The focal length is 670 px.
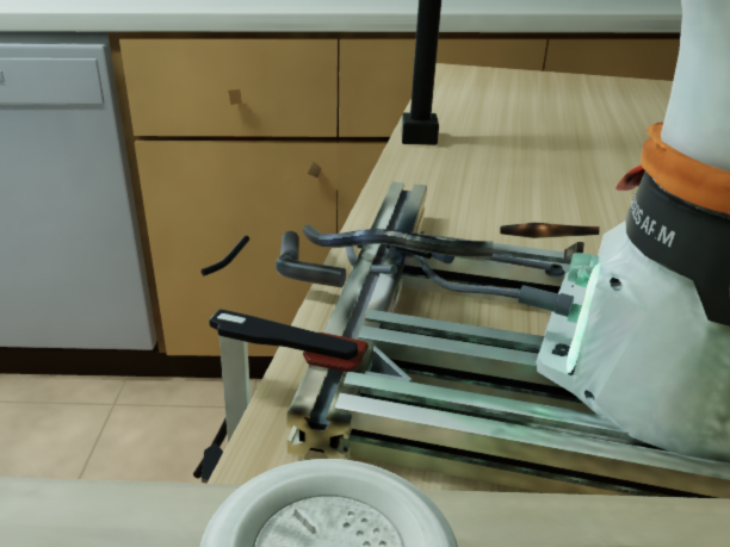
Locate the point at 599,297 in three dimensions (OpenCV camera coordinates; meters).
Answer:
(0.141, 0.015, 0.416)

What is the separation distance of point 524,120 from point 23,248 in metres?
1.214

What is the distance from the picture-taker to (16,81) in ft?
4.657

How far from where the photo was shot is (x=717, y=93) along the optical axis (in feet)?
1.105

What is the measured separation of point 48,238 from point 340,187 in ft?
2.360

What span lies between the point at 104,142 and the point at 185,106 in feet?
0.666

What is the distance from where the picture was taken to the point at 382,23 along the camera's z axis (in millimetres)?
1407

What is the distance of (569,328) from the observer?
19.64 inches

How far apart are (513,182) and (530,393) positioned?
0.437 metres

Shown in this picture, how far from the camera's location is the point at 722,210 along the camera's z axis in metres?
0.344

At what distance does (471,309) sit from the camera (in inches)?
23.40

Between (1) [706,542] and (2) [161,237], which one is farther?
(2) [161,237]

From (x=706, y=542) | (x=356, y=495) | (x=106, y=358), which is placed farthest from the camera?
(x=106, y=358)

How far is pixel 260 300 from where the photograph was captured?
170.3cm

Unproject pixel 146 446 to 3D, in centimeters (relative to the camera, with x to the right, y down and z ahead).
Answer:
(-53.8, 42.5, 159.5)

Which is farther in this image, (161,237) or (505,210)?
(161,237)

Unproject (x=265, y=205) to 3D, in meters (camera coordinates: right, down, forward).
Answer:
(-0.236, -0.158, 1.584)

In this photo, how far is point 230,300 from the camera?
1700 millimetres

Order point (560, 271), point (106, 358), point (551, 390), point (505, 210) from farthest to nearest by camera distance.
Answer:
point (106, 358) → point (505, 210) → point (560, 271) → point (551, 390)

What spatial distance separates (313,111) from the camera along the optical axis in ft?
4.883

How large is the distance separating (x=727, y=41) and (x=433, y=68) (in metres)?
0.639

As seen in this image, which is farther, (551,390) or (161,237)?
(161,237)

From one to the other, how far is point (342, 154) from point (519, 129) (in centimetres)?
56.3
